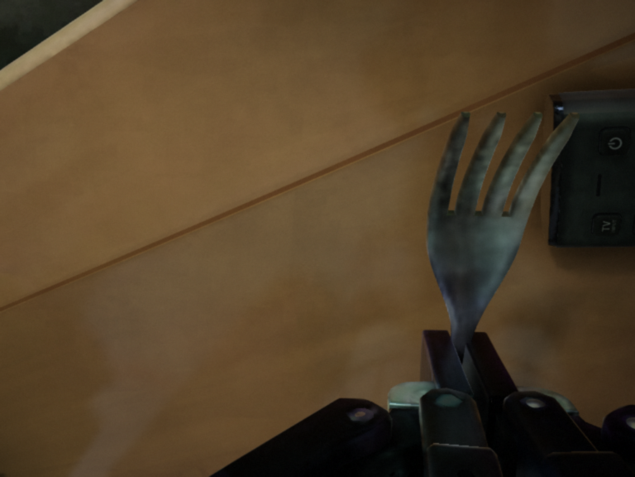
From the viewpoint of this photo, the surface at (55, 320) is 28.5 cm away.
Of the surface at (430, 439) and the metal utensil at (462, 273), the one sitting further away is the metal utensil at (462, 273).
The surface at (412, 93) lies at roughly 19.9 cm from the camera.
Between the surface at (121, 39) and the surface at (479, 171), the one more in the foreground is the surface at (479, 171).
